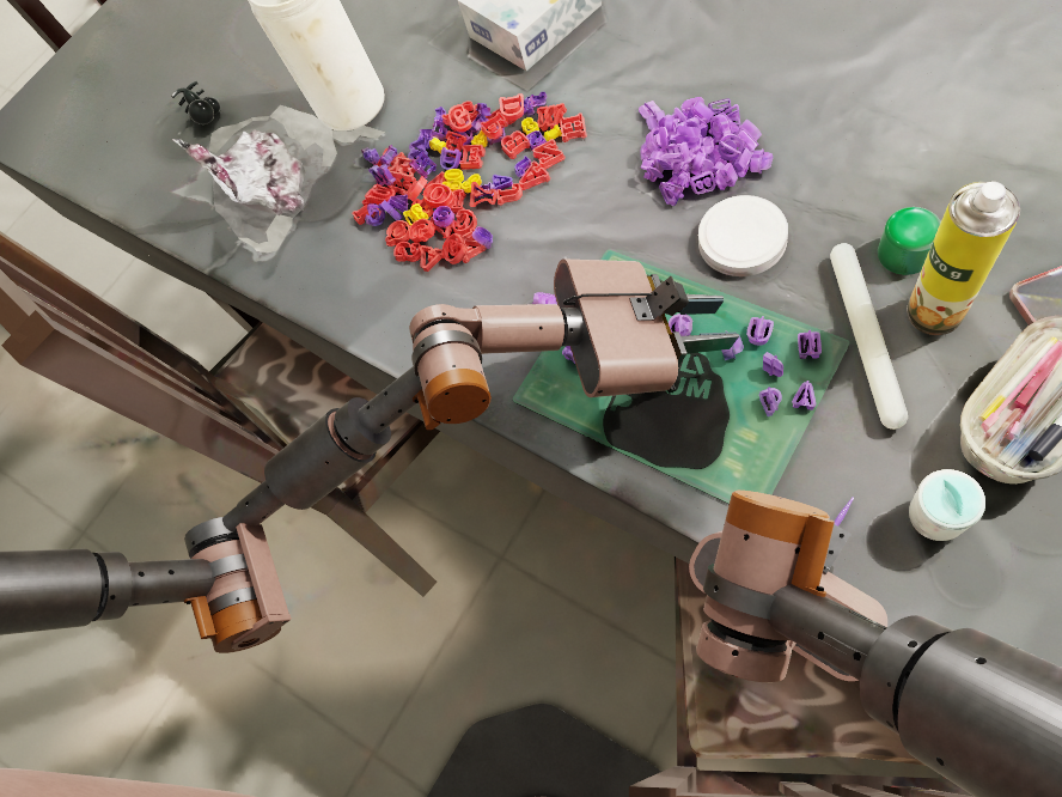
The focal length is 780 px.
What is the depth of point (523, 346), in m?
0.714
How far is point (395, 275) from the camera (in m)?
0.969
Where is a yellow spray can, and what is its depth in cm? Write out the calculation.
Position in the image: (978, 247)
Edges: (932, 243), (988, 271)
Apparent span = √((988 - 932)² + (271 - 243)²) = 63 px
Physical span ≈ 5.7 cm
Distance = focal length · physical span / apparent span = 780 · 5.7 / 63 = 70.6 cm
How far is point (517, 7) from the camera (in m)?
1.028
